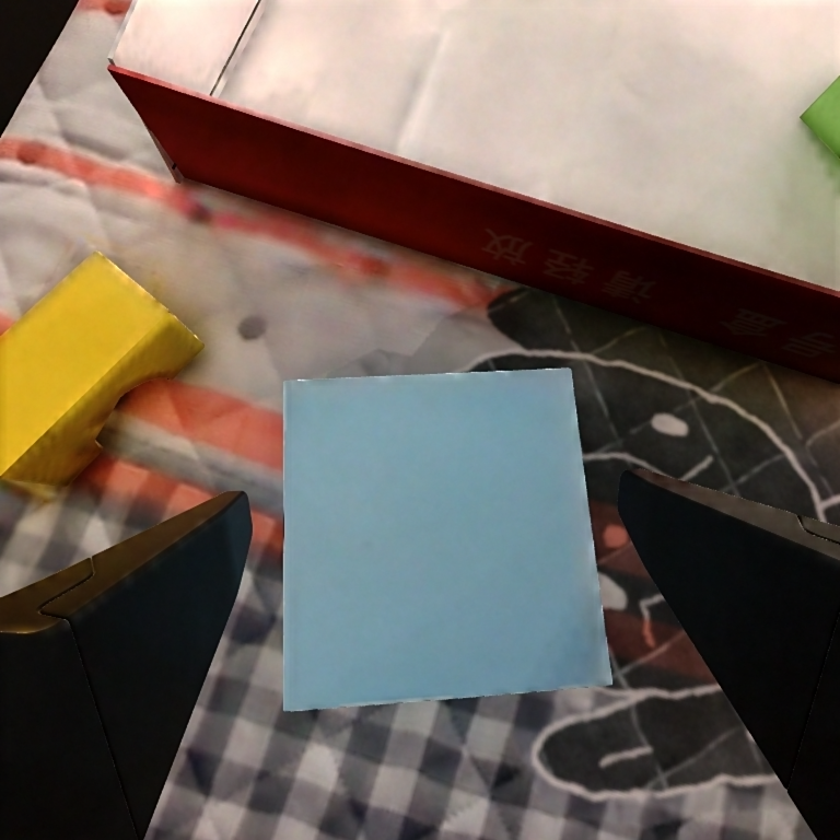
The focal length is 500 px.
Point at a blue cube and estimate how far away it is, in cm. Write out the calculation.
Pixel: (396, 494)
Edge pixels: (423, 374), (448, 698)
Apparent size = √((448 − 423)² + (698 − 374)²) = 325 px
Actual size ≈ 6.0 cm
Depth = focal length × actual size / apparent size = 500 × 6.0 / 325 = 9.2 cm
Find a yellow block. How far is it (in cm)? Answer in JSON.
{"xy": [41, 403], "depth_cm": 12.9}
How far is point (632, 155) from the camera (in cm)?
17.9
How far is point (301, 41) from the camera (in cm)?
18.5
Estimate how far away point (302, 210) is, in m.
0.170
